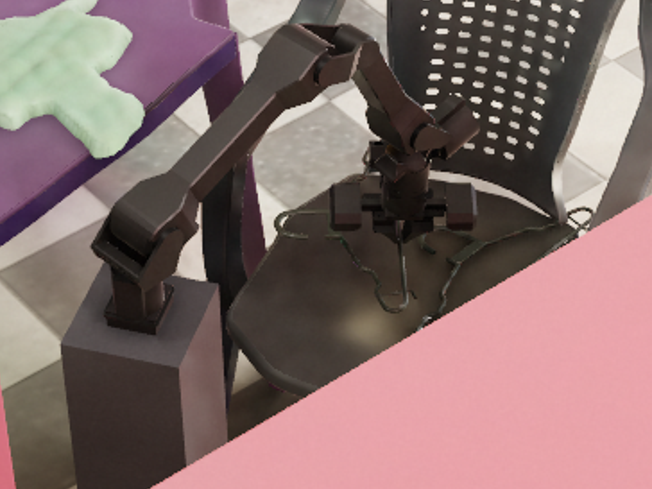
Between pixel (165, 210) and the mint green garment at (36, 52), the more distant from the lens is the mint green garment at (36, 52).
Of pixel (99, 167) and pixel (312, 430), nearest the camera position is pixel (312, 430).
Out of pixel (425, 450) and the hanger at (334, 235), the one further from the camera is the hanger at (334, 235).
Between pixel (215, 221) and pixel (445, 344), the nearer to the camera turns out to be pixel (445, 344).
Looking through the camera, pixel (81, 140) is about ten feet away.
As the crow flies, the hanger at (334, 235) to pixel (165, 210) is two feet.
